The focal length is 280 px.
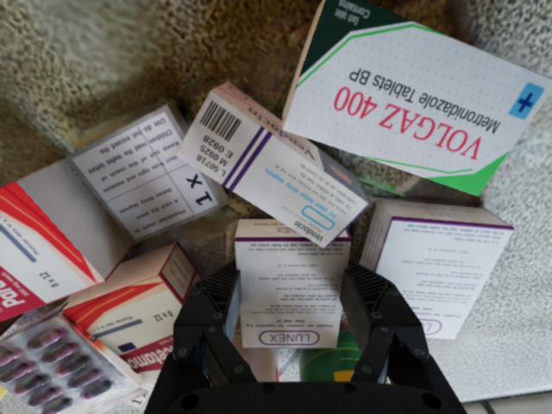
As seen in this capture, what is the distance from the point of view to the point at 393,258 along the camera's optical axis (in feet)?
0.60

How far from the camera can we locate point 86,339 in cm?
19.5

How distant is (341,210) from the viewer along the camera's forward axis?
0.15 meters

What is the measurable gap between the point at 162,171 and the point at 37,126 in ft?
0.27

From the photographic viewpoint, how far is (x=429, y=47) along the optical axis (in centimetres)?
11.3

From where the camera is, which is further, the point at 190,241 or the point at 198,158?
the point at 190,241

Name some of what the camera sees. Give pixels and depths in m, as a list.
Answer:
- white box [254, 167]: 0.140 m
- capsule blister pack [52, 367]: 0.203 m
- medicine package [133, 161]: 0.169 m

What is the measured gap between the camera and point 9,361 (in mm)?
196

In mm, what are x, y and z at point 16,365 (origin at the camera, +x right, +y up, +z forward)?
(-183, -112, 200)

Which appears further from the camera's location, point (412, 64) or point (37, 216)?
point (37, 216)

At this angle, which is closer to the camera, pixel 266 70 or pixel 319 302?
pixel 266 70

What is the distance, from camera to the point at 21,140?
176 millimetres

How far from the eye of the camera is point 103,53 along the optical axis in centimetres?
15.5

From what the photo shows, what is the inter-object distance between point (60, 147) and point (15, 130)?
0.03 meters

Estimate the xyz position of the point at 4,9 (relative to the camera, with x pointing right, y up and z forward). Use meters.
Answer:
(-0.141, 0.102, 0.146)

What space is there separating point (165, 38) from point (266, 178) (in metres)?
0.09

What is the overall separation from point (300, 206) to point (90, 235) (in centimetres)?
13.1

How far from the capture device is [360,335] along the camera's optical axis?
14.7 cm
